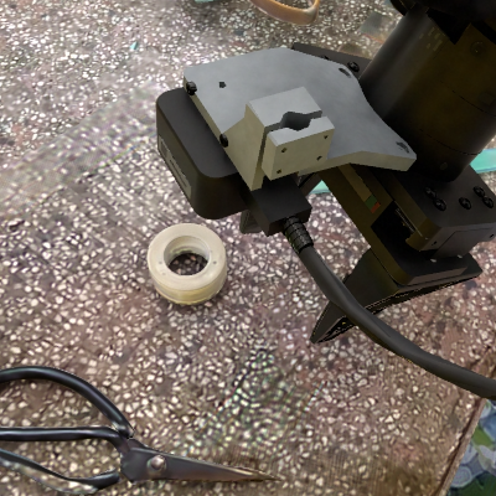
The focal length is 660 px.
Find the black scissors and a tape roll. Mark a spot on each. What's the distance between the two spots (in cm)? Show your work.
Black scissors: at (144, 470), depth: about 31.0 cm
Tape roll: at (174, 287), depth: about 34.0 cm
Offset across the image: about 8.7 cm
Depth offset = 34.0 - 31.0 = 3.0 cm
Straight-line distance = sqrt(offset across the image^2 + depth offset^2) = sqrt(8.7^2 + 3.0^2) = 9.2 cm
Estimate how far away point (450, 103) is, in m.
0.23
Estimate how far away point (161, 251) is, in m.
0.35
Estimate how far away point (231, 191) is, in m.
0.22
